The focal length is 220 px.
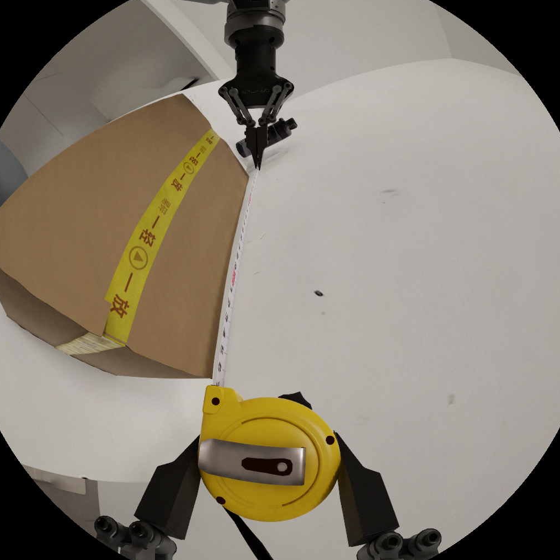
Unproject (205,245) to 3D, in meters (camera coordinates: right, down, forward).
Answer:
(-0.057, -0.027, 0.159)

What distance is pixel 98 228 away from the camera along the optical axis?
8.2 cm

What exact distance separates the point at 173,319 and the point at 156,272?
2.9 centimetres

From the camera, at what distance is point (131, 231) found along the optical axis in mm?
100

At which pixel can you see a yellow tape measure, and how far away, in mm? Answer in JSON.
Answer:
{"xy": [281, 462], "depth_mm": 62}

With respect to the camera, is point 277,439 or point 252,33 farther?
point 252,33

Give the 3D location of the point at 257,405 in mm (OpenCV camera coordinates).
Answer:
(-9, 53, 81)

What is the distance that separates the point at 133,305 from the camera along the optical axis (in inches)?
3.62

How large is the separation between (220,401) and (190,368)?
4.1 cm

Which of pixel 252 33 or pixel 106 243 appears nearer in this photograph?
pixel 106 243

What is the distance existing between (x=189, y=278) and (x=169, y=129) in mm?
140

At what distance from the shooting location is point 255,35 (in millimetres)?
134

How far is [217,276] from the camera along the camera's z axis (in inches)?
6.45

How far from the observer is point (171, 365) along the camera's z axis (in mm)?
102

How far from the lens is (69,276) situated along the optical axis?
0.209 ft

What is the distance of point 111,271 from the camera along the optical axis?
8.5 cm

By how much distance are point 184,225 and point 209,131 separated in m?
0.152

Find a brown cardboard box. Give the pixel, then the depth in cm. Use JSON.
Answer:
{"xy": [97, 286], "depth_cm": 7.6}
